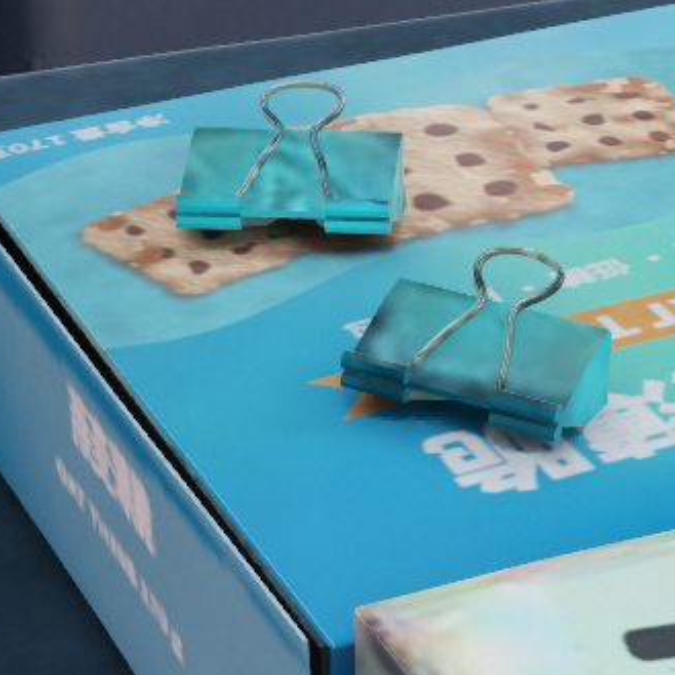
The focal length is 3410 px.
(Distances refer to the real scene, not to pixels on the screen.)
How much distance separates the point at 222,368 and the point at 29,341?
0.045 metres

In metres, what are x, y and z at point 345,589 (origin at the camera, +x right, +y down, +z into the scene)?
(0.001, 0.031, 0.426)

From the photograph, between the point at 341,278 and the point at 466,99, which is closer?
the point at 341,278

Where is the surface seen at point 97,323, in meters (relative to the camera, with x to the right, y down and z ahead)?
(-0.034, -0.002, 0.491)

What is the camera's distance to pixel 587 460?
45.1cm

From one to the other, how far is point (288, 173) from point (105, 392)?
5.2 centimetres

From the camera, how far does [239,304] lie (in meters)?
0.494

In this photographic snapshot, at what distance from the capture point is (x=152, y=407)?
46.9 centimetres

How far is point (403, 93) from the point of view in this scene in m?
0.557

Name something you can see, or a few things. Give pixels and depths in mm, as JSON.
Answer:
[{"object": "teal binder clip", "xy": [524, 382], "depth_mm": 455}]

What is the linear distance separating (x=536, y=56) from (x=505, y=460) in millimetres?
134

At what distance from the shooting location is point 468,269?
500 mm

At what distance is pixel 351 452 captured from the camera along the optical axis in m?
0.455

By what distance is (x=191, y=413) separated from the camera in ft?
1.532

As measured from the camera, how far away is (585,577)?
1.369 ft

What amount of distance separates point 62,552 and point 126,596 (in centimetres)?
3.2

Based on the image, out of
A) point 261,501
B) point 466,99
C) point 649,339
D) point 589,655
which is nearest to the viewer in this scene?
point 589,655

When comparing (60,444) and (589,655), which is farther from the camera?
(60,444)
